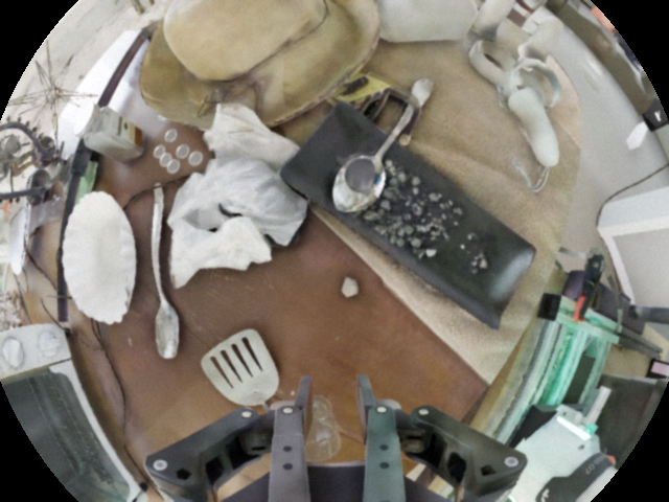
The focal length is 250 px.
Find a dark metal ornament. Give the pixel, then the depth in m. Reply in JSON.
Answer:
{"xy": [66, 169], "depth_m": 0.233}

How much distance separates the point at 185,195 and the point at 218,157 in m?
0.06

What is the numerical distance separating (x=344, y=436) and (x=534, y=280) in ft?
0.98

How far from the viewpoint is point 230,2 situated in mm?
123

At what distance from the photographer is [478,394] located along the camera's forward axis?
0.23 meters

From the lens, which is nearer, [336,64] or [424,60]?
[336,64]

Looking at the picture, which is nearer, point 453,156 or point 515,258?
point 515,258

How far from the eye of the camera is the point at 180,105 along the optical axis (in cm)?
24.3

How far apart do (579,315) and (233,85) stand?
55.3 cm

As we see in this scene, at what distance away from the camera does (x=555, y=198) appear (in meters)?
0.24

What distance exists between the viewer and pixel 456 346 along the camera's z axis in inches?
9.27

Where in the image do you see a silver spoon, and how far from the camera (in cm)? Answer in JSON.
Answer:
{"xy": [362, 200], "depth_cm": 23.1}

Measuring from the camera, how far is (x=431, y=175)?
23.5 centimetres

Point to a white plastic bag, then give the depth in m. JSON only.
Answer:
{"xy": [249, 191], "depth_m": 0.211}

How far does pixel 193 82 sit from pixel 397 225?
0.31 m

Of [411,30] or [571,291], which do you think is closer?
[411,30]

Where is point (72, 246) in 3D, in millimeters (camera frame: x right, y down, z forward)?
(-351, -6, 197)

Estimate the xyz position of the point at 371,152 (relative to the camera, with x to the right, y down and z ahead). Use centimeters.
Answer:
(3.7, -9.8, 22.9)

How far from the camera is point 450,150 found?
0.790 feet

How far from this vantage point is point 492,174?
0.24 m

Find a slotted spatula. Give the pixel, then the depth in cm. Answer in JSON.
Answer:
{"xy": [264, 380], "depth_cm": 22.8}
